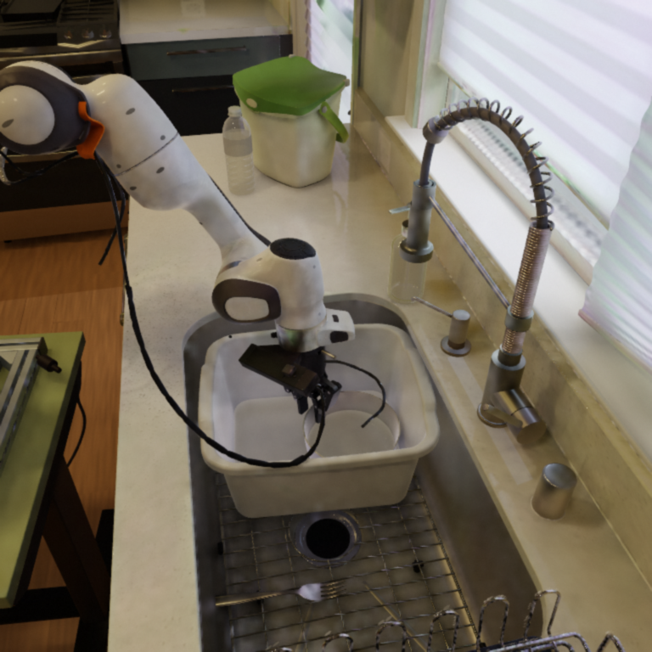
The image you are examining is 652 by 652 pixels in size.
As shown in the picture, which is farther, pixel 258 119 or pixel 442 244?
pixel 258 119

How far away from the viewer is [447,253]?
124.0 centimetres

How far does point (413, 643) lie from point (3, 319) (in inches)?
88.65

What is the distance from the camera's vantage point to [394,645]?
0.925 metres

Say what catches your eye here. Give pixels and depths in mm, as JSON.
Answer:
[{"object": "steel air gap cap", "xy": [548, 504], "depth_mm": 798}, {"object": "clear water bottle", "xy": [243, 144], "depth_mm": 1417}, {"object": "bin", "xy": [270, 97], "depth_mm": 1398}, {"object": "dish rack", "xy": [531, 642], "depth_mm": 578}, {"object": "steel tap", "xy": [510, 356], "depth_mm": 860}, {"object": "wire grid", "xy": [416, 564], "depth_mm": 997}]

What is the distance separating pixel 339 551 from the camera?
105.7 cm

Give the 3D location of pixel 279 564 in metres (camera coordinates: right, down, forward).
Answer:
(-0.076, 0.390, 1.026)

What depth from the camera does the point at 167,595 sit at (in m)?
0.734

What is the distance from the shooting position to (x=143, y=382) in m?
1.007

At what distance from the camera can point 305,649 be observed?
922mm

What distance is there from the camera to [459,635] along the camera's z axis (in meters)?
0.933

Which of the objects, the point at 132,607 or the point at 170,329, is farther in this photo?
the point at 170,329

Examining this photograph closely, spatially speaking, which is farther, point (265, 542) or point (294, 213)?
point (294, 213)

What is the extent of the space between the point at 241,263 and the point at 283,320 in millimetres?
113

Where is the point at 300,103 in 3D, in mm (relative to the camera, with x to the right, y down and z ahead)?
(-56, -484, 1370)

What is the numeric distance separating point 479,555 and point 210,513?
448 millimetres

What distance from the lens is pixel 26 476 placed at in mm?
1067

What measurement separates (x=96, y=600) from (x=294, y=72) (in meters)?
1.298
